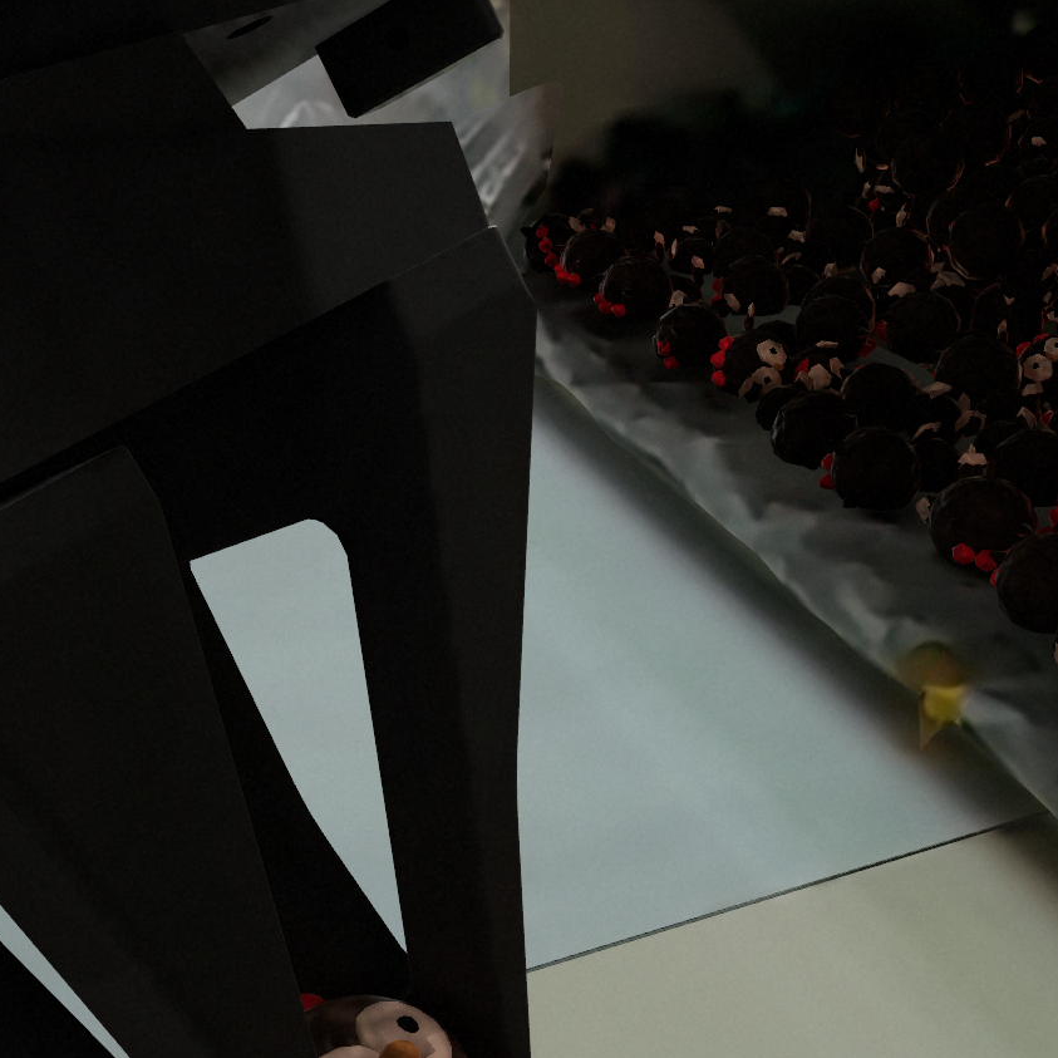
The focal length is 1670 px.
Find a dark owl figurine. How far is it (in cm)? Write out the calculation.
Pixel: (901, 473)
Endpoints: (887, 428), (892, 509)
Size in the image = √((892 - 887)² + (509 - 428)²) = 81 px
True size ≈ 2.0 cm
Depth = focal length × true size / size in the image = 1670 × 2.0 / 81 = 41.2 cm
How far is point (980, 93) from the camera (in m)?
0.603
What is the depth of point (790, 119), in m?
0.603
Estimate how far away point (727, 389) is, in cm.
46.6
